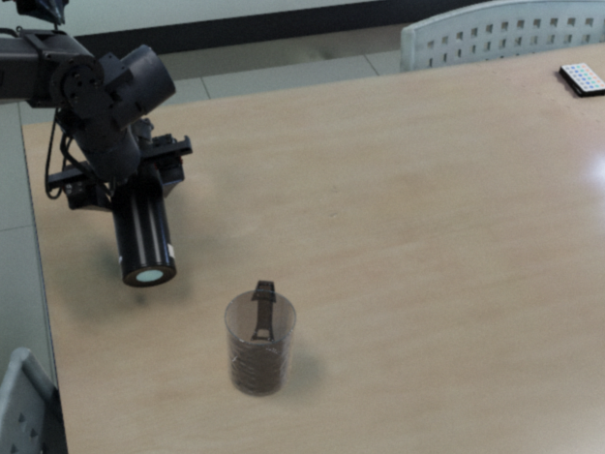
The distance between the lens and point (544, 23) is 1.53 meters.
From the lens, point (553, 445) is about 0.86 meters away.
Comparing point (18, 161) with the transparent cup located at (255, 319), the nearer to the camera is the transparent cup located at (255, 319).
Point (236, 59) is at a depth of 2.78 meters.
